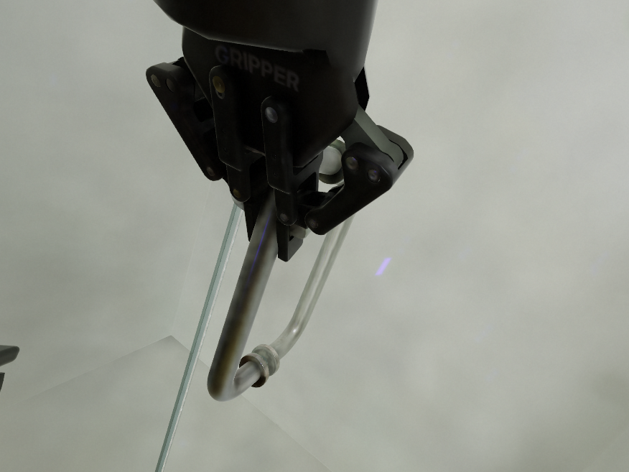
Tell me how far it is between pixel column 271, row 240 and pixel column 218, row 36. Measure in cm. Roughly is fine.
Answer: 11 cm.
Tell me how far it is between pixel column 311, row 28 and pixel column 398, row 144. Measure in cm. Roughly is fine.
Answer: 5 cm.
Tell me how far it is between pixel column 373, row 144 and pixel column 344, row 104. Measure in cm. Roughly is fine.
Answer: 2 cm.
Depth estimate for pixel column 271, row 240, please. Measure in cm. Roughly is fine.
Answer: 18 cm.
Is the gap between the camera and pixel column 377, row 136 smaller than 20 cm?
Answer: Yep.
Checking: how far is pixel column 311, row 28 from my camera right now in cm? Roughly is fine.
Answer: 9 cm.
